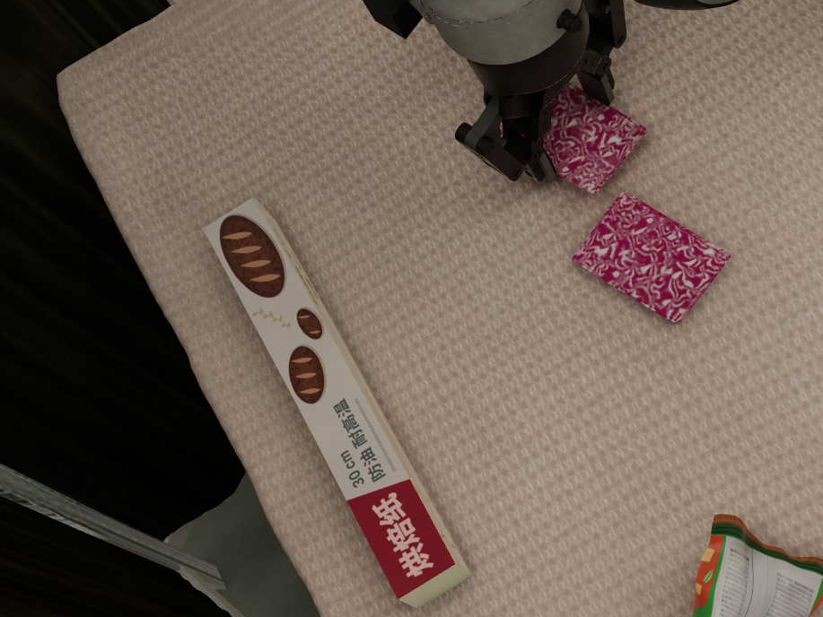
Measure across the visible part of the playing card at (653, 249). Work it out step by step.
Real size ≈ 5.8 cm
Endpoints: (627, 295), (671, 221)
Apparent size = √((671 − 627)² + (295 − 221)²) = 86 px
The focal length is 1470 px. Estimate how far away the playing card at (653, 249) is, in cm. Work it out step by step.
Distance = focal length × real size ÷ apparent size = 1470 × 5.8 ÷ 86 = 99.1 cm
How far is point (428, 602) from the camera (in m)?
0.946
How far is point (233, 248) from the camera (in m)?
1.013
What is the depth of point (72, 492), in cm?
149.2
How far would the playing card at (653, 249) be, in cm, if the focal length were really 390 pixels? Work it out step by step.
Distance = focal length × real size ÷ apparent size = 390 × 5.8 ÷ 86 = 26.3 cm
